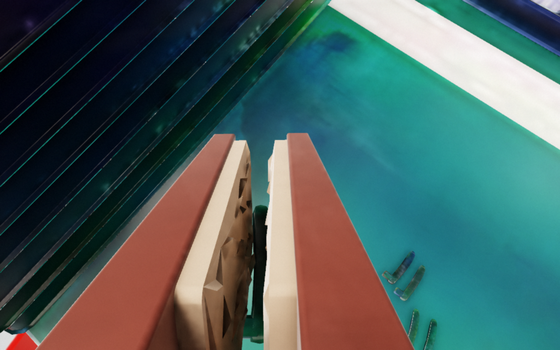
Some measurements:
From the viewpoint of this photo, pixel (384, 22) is 0.281 m away.
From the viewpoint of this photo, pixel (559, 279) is 0.220 m away.
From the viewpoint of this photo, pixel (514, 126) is 0.252 m away.
